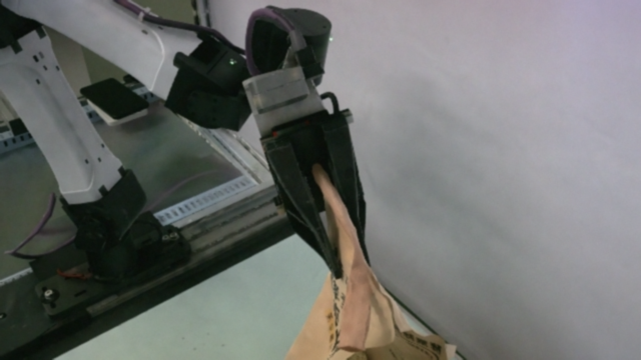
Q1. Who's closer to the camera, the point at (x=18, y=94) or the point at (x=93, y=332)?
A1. the point at (x=18, y=94)

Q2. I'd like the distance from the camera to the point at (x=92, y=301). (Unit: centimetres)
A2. 78.5cm

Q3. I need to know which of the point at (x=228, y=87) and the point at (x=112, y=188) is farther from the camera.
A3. the point at (x=112, y=188)

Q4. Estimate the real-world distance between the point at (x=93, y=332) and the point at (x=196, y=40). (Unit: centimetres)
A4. 41.1cm

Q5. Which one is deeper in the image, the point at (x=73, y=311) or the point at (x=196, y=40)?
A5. the point at (x=73, y=311)

